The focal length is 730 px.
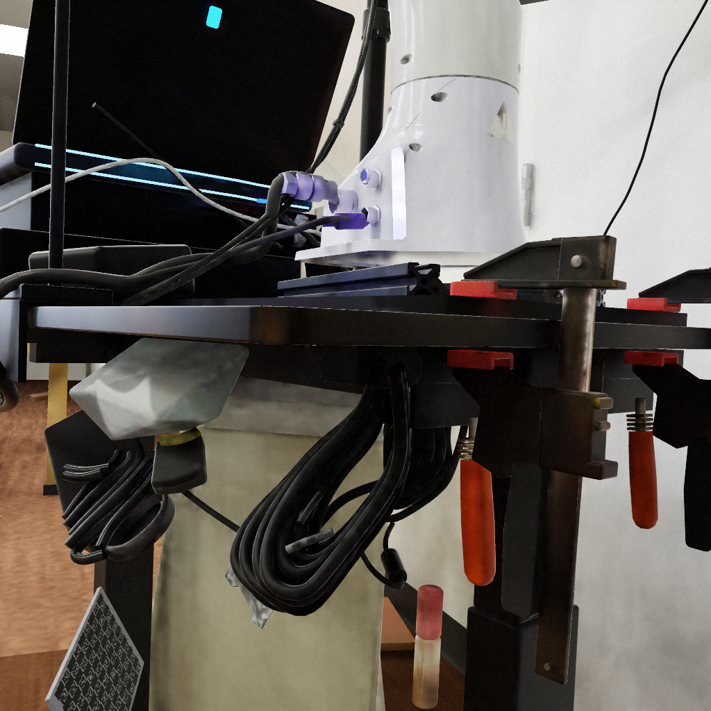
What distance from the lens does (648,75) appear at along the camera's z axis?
1.179 meters

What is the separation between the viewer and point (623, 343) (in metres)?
0.465

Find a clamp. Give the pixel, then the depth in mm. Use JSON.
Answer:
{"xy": [548, 502], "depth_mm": 421}

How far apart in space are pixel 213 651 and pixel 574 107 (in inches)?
45.40

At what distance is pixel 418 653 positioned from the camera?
4.822ft

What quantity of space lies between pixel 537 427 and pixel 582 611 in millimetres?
1004

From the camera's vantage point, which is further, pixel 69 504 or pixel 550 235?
pixel 550 235

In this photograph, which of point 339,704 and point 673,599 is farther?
point 339,704

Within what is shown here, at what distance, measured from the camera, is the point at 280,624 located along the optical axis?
1.206 metres

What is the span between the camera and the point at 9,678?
1.546 metres

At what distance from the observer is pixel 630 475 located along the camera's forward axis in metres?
0.597

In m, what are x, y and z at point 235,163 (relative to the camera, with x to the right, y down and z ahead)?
(-0.149, -0.238, 0.911)

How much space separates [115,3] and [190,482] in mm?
526

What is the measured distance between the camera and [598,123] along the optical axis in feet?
4.217

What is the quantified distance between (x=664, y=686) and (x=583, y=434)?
0.921 m

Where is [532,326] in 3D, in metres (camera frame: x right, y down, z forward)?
(0.098, -0.016, 0.404)

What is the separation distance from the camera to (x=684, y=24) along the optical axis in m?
1.113

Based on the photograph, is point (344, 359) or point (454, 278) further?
point (454, 278)
